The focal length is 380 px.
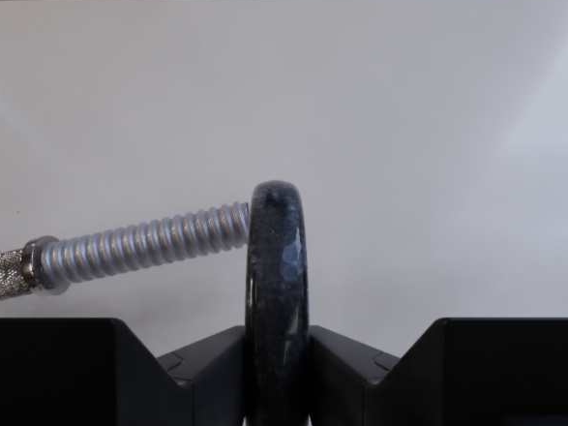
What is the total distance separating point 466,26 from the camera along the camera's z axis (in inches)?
13.29

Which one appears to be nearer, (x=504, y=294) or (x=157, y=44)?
(x=504, y=294)

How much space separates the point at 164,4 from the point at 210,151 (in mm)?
221

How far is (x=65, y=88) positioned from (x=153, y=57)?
8.7 centimetres

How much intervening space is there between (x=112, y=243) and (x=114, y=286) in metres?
0.071

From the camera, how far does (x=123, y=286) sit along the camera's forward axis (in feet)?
0.805

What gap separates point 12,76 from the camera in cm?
37.3

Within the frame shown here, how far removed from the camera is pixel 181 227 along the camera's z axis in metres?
0.188

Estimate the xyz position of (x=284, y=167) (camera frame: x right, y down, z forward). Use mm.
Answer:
(1, -34, 281)

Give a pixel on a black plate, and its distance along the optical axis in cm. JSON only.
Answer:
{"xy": [273, 332], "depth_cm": 8.3}

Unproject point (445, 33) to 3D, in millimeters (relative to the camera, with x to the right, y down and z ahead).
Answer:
(141, -157, 336)

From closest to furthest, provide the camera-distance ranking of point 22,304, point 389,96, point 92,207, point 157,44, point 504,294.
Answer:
point 504,294
point 22,304
point 92,207
point 389,96
point 157,44

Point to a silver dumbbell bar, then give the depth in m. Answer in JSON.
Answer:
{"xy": [14, 273], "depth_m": 0.188}

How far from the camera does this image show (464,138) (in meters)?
0.277

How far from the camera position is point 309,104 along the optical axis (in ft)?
1.019

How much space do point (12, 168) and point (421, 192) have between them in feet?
1.062

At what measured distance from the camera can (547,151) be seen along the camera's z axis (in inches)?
10.41

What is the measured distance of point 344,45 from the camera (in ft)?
1.124

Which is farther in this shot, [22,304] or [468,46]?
[468,46]
